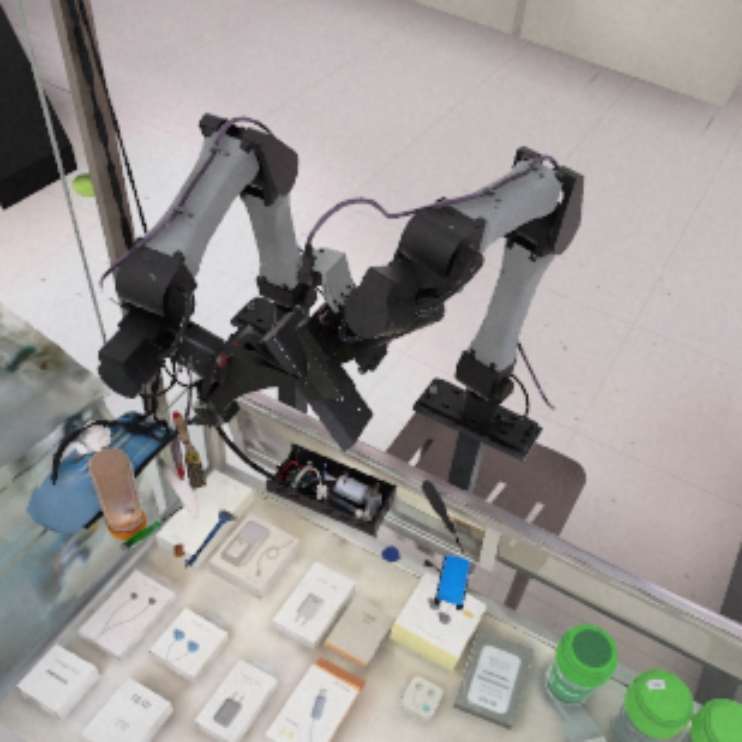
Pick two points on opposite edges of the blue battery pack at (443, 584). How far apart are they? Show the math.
Real size: about 7.2 cm
Opposite edges: (440, 602), (449, 555)
Apparent size = sqrt((449 - 440)^2 + (602 - 555)^2) = 48 px
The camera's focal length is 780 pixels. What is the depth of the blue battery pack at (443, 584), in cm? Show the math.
Distance = focal length * real size / apparent size = 780 * 7.2 / 48 = 117.0 cm
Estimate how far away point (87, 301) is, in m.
2.476
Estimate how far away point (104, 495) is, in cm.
103.0
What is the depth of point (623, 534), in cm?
214.8
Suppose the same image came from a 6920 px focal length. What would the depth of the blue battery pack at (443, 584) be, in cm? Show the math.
Distance = focal length * real size / apparent size = 6920 * 7.2 / 48 = 1038.0 cm
